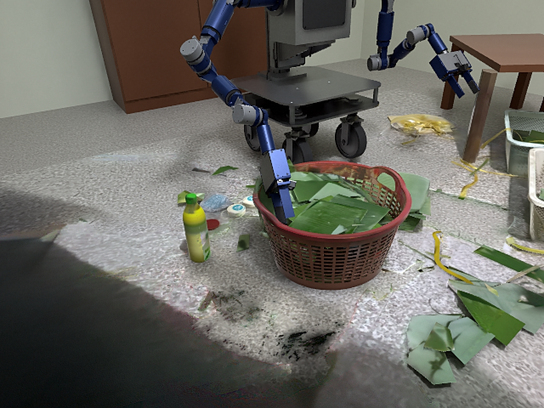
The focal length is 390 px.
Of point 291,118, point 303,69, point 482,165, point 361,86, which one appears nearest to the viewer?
point 291,118

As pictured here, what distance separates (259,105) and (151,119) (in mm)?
1126

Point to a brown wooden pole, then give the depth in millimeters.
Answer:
(478, 127), 1714 millimeters

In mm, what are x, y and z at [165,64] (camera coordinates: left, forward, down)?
(720, 2625, -944)

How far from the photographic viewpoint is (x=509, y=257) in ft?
3.948

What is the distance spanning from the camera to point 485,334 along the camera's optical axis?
0.931 metres

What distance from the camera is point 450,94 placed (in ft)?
7.975

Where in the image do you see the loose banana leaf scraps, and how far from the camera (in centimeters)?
(467, 337), 92.9 centimeters

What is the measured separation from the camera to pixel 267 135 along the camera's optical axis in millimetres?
1114

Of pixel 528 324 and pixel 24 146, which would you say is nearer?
pixel 528 324

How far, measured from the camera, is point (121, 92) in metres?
2.576

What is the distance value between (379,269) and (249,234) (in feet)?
1.506

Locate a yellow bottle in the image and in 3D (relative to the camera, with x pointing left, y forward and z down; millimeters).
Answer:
[198, 245], at (227, 1202, 127)

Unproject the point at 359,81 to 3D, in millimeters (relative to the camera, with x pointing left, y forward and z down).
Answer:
(-392, 1731, -547)

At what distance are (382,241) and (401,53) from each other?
41.35 inches

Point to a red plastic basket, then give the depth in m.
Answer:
[314, 167], 1.333 m

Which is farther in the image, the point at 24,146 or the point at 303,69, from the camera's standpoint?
the point at 24,146

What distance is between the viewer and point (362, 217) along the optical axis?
1124mm

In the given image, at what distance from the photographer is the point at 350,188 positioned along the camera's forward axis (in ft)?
4.252

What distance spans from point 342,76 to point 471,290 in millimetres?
1131

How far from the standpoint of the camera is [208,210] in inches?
59.21
